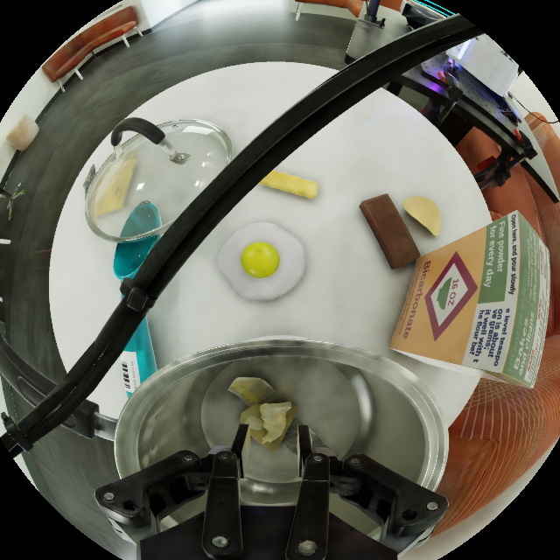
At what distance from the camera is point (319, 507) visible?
47mm

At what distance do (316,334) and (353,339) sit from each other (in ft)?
0.105

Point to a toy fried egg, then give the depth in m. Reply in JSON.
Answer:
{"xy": [266, 274], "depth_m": 0.172}

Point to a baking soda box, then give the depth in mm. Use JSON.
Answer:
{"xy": [485, 323], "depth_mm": 77}

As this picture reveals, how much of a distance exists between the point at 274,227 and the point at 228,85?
0.247m

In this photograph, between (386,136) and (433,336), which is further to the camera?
(386,136)

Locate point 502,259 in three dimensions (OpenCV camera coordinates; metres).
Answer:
(0.120, -0.011, 0.076)

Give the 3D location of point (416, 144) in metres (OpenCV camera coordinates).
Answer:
(0.174, -0.173, 0.209)

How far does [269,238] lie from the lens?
18.0cm

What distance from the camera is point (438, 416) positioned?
0.233 ft

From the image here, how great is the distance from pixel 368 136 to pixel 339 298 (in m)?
0.193

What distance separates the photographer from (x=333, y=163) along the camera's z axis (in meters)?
0.199

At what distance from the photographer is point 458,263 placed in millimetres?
117

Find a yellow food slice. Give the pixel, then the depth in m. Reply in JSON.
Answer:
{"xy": [432, 216], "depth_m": 0.182}

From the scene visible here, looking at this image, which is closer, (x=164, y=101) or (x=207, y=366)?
(x=207, y=366)

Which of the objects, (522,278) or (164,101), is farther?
(164,101)

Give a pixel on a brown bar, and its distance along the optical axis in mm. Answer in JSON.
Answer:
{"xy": [387, 231], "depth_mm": 177}

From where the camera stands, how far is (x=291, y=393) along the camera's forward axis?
6.38 inches

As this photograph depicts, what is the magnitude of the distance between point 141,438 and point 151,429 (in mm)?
12

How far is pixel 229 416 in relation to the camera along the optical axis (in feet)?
0.518

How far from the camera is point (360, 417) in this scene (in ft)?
0.518
